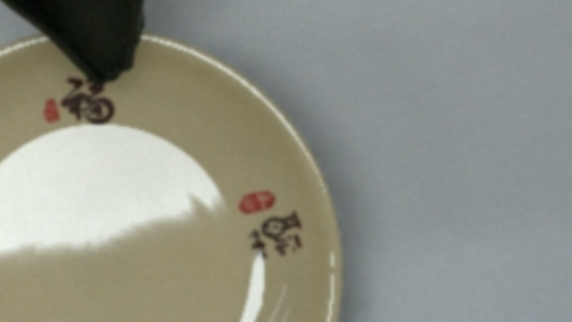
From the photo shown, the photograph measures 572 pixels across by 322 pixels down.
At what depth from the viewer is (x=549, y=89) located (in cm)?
81.0

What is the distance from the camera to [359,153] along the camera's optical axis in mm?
801

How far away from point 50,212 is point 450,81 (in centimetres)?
14.1

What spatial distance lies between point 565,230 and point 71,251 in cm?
16.1

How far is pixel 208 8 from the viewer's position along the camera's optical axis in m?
0.810

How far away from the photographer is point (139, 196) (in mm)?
765

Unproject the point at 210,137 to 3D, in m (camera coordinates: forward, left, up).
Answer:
(0.765, 0.024, 0.007)

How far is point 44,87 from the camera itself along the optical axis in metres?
0.761

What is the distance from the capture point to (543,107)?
80.8cm

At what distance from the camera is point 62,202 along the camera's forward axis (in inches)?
30.08

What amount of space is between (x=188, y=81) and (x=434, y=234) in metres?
0.099

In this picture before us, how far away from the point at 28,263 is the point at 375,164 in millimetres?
119

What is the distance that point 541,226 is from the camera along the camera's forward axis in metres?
0.798

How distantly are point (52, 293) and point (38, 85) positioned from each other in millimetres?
64

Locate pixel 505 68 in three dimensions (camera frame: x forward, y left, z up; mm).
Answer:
(811, -72, 30)

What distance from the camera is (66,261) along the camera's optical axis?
76.4 cm

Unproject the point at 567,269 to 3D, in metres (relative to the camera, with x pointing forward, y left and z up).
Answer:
(0.795, -0.090, -0.035)
